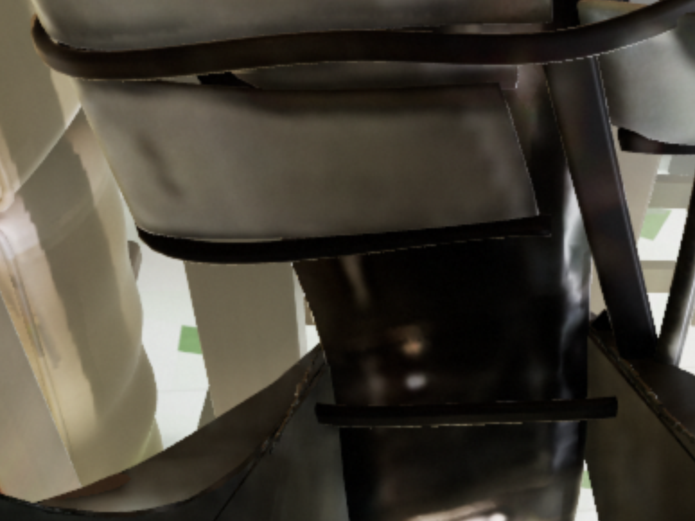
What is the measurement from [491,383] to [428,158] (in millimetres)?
48

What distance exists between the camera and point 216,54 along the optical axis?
81 mm

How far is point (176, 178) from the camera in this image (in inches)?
3.75

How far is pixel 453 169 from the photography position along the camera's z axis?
0.086 metres

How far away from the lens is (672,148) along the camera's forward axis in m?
0.081

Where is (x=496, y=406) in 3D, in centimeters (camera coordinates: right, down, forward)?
(2.1, 2.0, 10.4)

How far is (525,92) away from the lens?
10.1cm

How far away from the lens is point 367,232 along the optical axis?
0.094 meters

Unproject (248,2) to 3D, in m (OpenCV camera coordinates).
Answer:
(-0.010, -0.027, 0.080)

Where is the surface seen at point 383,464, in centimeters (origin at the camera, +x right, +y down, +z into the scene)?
(0.7, 3.3, 12.5)

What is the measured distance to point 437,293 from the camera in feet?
0.374

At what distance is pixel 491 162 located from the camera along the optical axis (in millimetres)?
84

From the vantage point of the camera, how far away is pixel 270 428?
95 mm

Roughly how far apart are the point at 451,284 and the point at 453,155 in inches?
1.30
